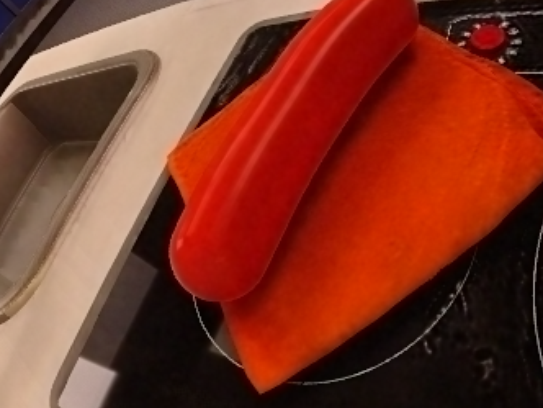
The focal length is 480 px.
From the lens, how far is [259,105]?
12.7cm

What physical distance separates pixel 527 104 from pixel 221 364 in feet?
0.358

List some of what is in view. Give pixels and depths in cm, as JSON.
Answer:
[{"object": "red toy sausage", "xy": [287, 130], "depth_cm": 12.2}]

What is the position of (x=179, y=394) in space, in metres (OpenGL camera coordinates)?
(-0.026, -0.054, -0.129)

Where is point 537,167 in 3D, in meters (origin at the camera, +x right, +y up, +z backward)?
(0.064, 0.008, -0.104)

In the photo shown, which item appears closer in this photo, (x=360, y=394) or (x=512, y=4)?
(x=360, y=394)

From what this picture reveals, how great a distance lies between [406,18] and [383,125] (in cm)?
3.4

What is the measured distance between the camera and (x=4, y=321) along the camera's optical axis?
0.203m

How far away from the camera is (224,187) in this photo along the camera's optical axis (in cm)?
11.7

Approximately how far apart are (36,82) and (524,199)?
0.372 metres

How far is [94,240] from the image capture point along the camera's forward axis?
0.198 metres

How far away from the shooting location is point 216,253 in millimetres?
112

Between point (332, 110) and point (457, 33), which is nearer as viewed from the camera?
point (332, 110)

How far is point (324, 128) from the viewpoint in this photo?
0.418 feet

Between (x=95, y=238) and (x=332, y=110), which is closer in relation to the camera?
(x=332, y=110)

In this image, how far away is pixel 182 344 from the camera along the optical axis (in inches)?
5.44

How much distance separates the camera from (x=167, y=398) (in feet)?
0.426

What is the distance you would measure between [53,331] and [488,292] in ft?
0.532
